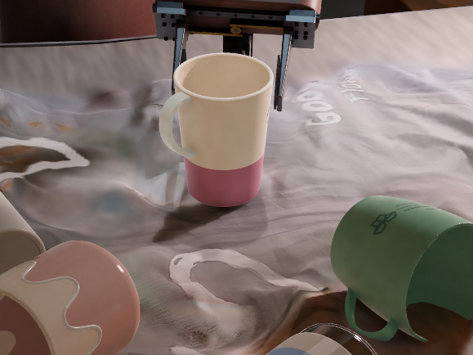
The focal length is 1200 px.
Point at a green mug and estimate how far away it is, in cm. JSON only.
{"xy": [394, 271], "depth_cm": 82.2}
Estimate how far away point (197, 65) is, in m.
0.987
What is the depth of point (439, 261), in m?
0.906
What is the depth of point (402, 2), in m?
1.506
